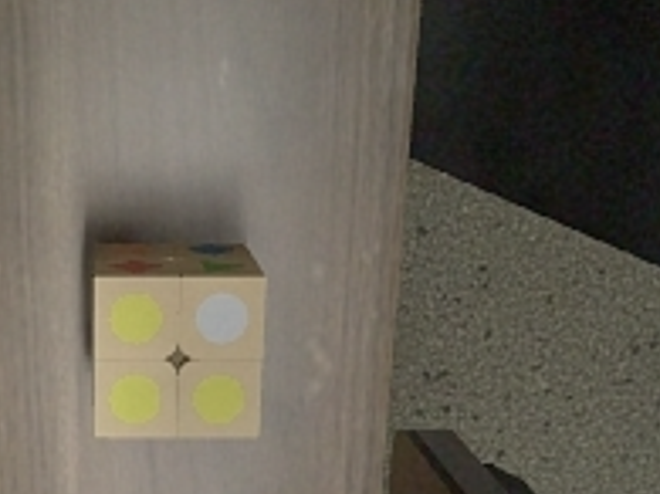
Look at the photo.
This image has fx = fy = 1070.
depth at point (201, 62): 340 millimetres
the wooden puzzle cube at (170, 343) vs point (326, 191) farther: point (326, 191)
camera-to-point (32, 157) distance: 334 millimetres
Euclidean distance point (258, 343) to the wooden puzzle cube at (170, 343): 25 millimetres
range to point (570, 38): 555 millimetres
